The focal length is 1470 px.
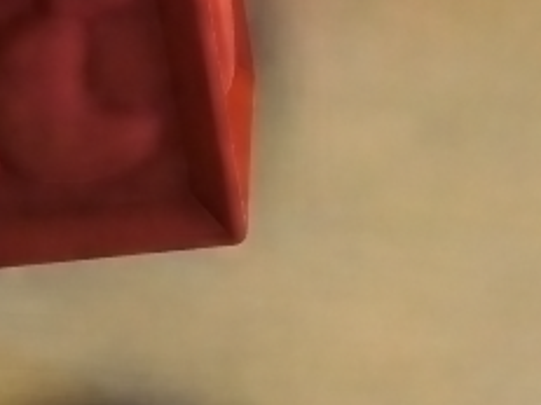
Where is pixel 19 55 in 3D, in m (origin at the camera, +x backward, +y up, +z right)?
(-0.190, 0.019, -0.032)

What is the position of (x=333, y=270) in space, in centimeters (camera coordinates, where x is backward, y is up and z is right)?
(-27.0, -1.2, 1.2)

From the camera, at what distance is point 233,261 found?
0.882ft

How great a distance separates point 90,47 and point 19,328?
0.325 ft

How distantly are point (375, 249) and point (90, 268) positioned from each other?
0.052 m

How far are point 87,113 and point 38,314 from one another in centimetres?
8.9

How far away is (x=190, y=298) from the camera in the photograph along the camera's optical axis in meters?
0.273

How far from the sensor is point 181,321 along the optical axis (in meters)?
0.276

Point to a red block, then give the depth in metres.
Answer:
(78, 99), 0.194 metres

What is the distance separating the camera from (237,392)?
0.284 m

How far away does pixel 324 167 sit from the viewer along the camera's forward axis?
0.259 metres

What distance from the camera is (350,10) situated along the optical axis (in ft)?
0.800

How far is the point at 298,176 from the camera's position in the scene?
26.0 centimetres

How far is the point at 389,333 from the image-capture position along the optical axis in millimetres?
277
